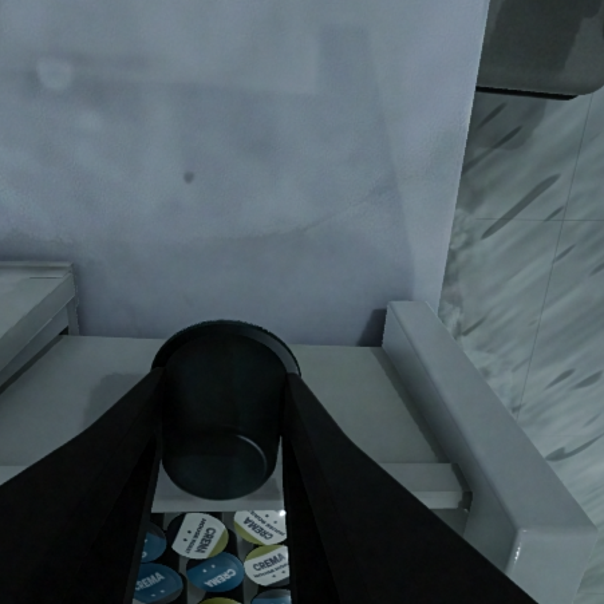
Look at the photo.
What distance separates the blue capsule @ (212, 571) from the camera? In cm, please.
31.4 cm
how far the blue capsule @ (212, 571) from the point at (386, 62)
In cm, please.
33.1 cm
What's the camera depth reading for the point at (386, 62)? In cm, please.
23.4 cm
